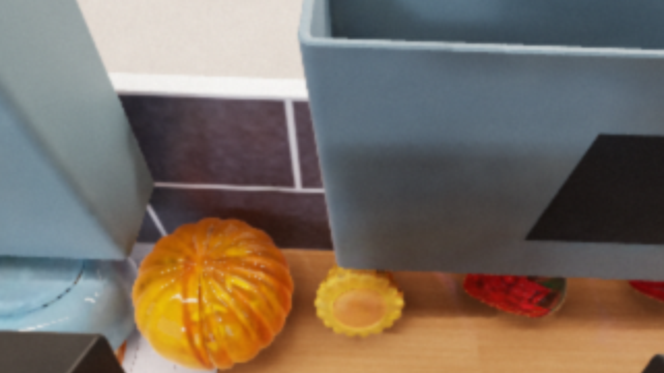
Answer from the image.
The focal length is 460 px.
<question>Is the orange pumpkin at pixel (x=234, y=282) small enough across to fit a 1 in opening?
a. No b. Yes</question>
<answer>a</answer>
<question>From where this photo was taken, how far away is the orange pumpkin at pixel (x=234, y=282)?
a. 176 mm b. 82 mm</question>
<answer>a</answer>
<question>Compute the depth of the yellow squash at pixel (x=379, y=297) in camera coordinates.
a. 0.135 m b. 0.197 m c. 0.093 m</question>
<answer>b</answer>
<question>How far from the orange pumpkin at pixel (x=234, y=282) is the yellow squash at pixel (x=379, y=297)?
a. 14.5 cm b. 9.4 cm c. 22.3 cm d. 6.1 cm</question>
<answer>d</answer>
